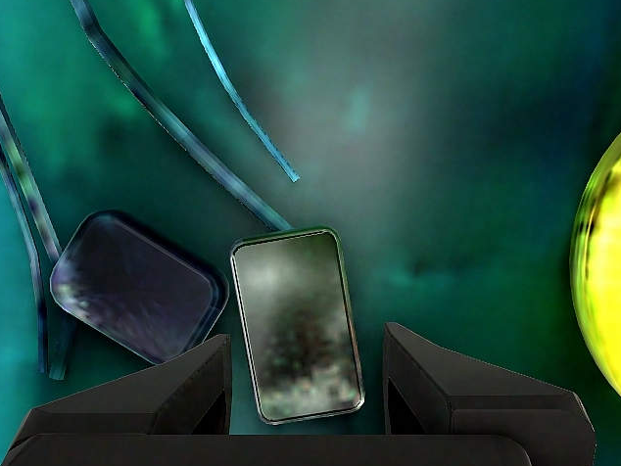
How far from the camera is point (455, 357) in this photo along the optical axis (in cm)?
15.4

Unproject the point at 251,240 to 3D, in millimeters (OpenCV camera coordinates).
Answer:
(-13, 2, 203)

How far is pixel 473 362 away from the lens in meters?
0.150

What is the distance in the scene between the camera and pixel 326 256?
20.4cm

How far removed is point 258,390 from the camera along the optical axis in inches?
8.19

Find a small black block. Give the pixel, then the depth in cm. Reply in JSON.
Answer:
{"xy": [120, 255], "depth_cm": 20.6}

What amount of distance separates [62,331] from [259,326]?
0.158ft

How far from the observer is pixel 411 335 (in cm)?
17.9

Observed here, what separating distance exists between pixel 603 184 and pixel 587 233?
0.037 feet

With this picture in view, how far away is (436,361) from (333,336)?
58 mm

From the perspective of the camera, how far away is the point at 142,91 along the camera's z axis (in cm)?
21.2

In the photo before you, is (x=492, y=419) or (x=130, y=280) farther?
(x=130, y=280)

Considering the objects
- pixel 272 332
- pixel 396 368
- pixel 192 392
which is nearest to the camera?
pixel 192 392

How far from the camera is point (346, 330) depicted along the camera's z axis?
206 mm

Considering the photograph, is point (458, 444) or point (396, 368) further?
point (396, 368)

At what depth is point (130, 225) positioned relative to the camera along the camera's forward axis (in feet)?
0.676

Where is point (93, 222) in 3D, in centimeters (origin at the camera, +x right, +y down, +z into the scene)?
(-4.9, -0.2, 20.6)

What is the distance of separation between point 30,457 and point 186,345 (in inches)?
3.48
